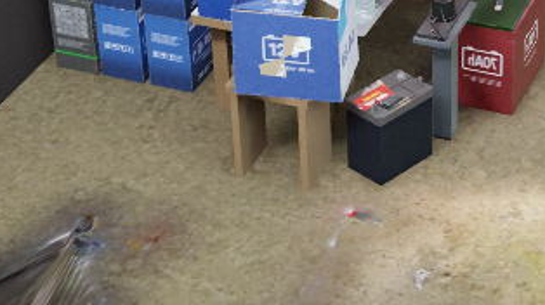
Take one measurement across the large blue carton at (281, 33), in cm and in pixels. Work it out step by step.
Real size ≈ 32.2 cm
Edge pixels: (232, 36), (357, 29)
Apparent size = √((357 − 232)² + (36 − 29)²) = 125 px
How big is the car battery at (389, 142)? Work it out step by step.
Real size ≈ 28.1 cm
Edge pixels: (389, 72), (389, 181)
Apparent size = 181 − 72 = 109 px
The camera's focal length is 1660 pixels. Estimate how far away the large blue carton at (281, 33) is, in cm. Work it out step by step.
Depth = focal length × real size ÷ apparent size = 1660 × 32.2 ÷ 125 = 427.6 cm
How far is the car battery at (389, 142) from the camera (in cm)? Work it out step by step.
Depth = focal length × real size ÷ apparent size = 1660 × 28.1 ÷ 109 = 427.9 cm
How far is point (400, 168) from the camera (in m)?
4.278
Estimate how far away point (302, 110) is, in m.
4.104
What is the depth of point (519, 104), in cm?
456.1
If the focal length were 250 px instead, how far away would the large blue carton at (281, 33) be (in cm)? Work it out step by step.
Depth = focal length × real size ÷ apparent size = 250 × 32.2 ÷ 125 = 64.4 cm
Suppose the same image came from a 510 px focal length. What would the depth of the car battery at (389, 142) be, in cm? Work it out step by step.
Depth = focal length × real size ÷ apparent size = 510 × 28.1 ÷ 109 = 131.5 cm
